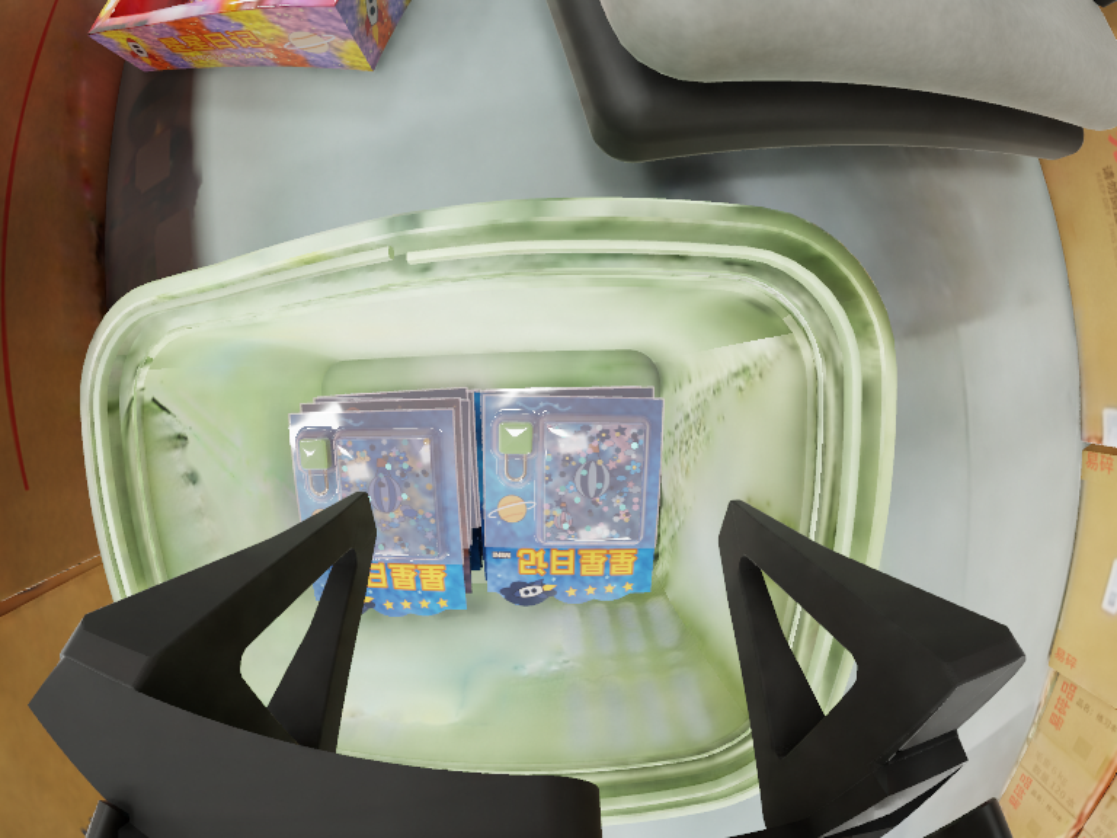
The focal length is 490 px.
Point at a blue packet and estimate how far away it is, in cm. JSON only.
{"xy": [578, 524], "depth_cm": 25.6}
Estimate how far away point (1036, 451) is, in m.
0.342
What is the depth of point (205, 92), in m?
0.285
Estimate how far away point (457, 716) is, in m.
0.205
